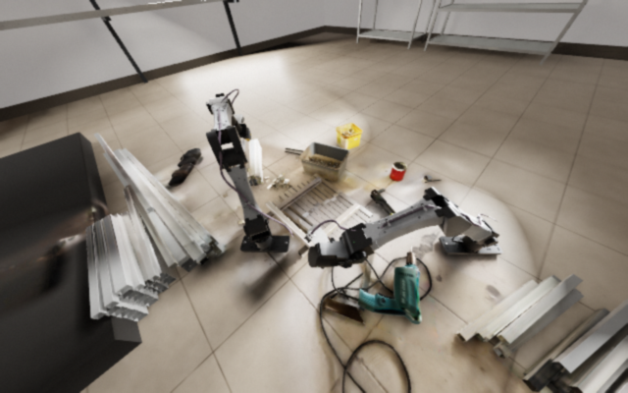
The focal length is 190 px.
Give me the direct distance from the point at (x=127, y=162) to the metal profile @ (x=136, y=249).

around 725 millimetres

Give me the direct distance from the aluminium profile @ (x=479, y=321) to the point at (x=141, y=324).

around 1075 millimetres

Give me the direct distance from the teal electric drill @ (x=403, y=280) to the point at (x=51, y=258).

around 1287 millimetres

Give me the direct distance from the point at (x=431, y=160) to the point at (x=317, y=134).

around 737 millimetres

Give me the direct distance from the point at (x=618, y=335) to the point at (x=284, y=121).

around 1742 millimetres

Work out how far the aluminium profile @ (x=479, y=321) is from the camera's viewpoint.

around 563 millimetres

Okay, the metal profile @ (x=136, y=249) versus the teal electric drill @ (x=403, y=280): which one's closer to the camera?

the teal electric drill

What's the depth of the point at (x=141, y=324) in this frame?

around 640 millimetres

